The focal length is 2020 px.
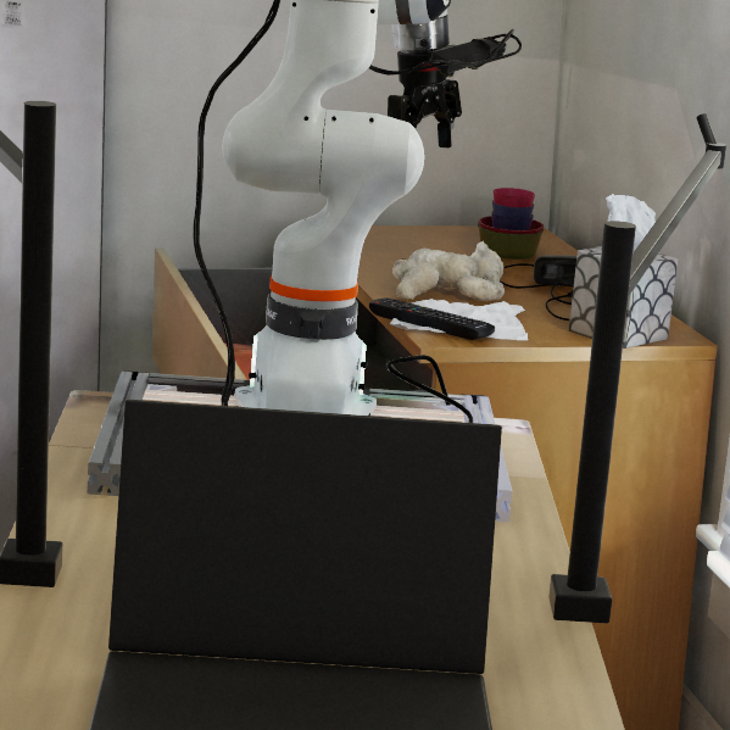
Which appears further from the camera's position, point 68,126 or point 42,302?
point 68,126

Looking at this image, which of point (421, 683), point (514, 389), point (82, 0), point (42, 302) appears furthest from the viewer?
point (82, 0)

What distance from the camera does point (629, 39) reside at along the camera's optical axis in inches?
136.34

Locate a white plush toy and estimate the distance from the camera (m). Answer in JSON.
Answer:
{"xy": [474, 278], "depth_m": 3.277}

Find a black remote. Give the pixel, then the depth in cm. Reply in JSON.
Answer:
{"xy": [400, 311], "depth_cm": 311.4}

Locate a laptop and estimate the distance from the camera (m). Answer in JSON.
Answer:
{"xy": [312, 528], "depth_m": 1.923}

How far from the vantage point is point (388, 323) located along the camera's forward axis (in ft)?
10.378

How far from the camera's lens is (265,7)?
368.1 cm

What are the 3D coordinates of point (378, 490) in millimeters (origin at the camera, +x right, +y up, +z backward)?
(13, -120, -1924)

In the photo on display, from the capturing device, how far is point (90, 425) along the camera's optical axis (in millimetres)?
2636

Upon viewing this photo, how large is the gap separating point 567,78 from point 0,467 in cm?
128.0

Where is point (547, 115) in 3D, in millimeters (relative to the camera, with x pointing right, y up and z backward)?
(350, 478, -3862)

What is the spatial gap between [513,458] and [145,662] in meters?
0.855

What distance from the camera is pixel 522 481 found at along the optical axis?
2.553 metres

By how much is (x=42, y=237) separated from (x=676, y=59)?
60.30 inches

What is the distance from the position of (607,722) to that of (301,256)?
2.874 feet

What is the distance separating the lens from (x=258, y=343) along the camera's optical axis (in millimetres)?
2639

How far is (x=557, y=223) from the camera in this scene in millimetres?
3880

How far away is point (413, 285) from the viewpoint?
10.691ft
